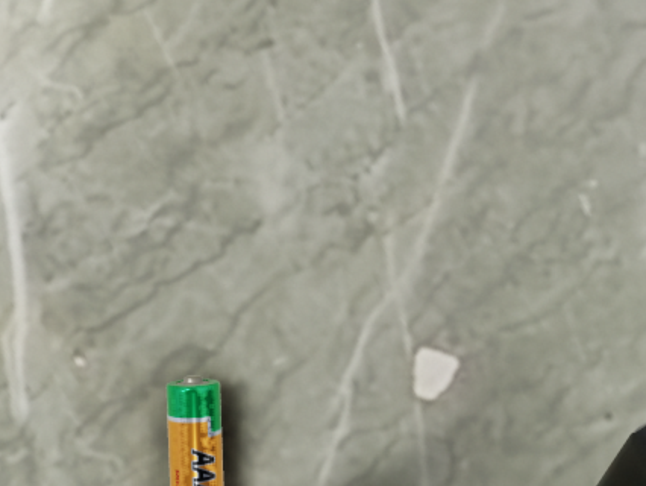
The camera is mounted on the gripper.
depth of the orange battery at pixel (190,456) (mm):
138
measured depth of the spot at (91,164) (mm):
147
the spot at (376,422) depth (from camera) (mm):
152
